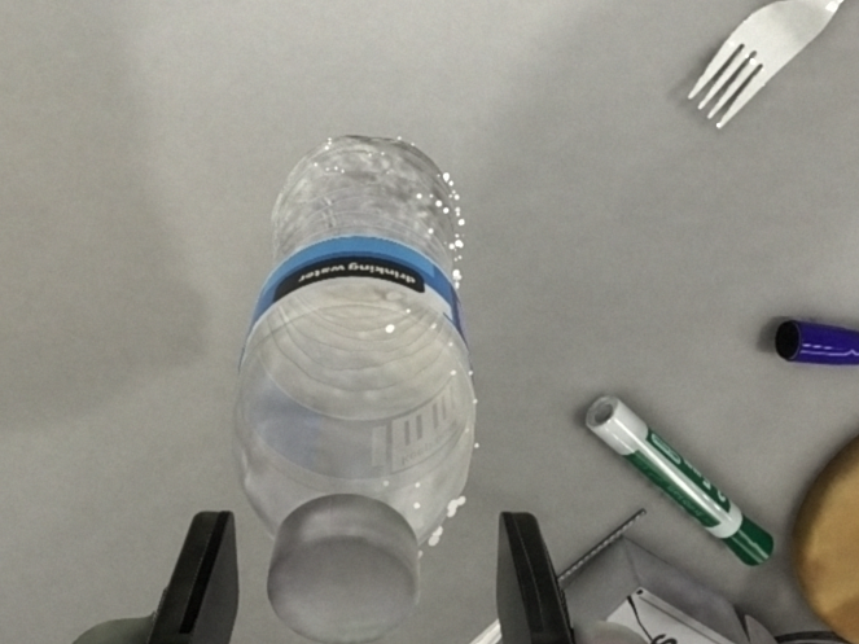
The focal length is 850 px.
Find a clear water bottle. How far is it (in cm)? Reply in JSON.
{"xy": [363, 420], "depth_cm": 17.9}
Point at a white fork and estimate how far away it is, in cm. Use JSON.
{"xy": [794, 18], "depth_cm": 30.6}
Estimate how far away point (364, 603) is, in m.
0.164
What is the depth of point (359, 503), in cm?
16.5
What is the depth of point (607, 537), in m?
0.416
